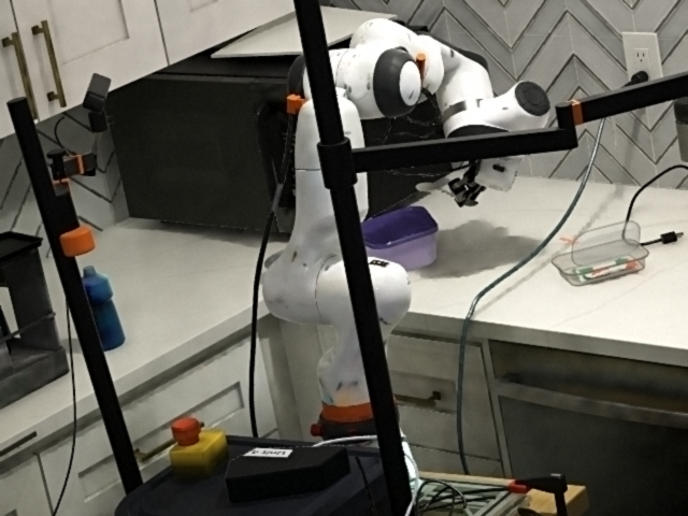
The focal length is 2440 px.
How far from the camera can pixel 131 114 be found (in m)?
4.791

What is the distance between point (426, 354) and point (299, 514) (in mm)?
794

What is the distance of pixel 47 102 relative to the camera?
14.380ft

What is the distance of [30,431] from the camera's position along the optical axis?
3.996 m

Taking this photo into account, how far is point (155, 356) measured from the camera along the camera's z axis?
419.6cm

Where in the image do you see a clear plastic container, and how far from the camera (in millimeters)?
(608, 252), 4108 millimeters

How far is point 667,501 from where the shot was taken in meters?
3.966

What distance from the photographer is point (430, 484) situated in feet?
12.759

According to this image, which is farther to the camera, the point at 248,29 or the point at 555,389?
the point at 248,29

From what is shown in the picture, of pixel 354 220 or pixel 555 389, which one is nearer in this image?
pixel 354 220

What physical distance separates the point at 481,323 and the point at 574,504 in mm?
396

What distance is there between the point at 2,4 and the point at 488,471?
1.178 m

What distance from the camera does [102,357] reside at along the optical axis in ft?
12.398

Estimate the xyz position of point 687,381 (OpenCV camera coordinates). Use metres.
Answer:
(0.541, 0.194, 3.842)

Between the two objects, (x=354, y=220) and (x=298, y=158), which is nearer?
(x=354, y=220)

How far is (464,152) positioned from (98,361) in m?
0.735

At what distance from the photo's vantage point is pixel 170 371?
4.283 metres

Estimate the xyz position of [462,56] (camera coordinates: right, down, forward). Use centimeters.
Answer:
(20.2, -34.2, 414.7)
